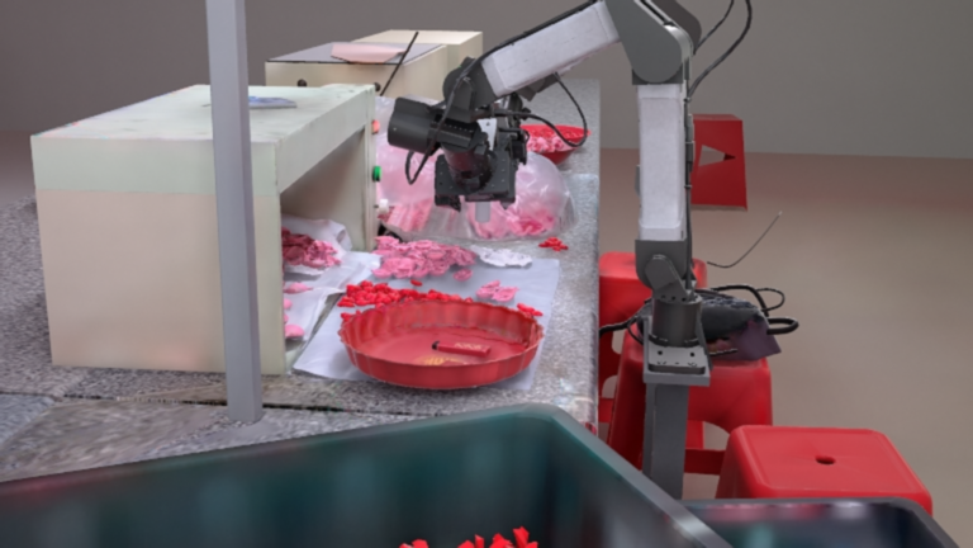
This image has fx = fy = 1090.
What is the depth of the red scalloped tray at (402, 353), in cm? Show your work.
Physical size ≈ 24.3 cm
Edges: (344, 344), (538, 344)
Size in the image = 538 − 344 = 194 px
Distance from the camera = focal length × physical size ÷ size in the image = 1090 × 24.3 ÷ 194 = 136.5 cm
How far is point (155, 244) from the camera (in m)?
1.299
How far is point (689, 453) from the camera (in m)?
2.468
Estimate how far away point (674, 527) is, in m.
0.726
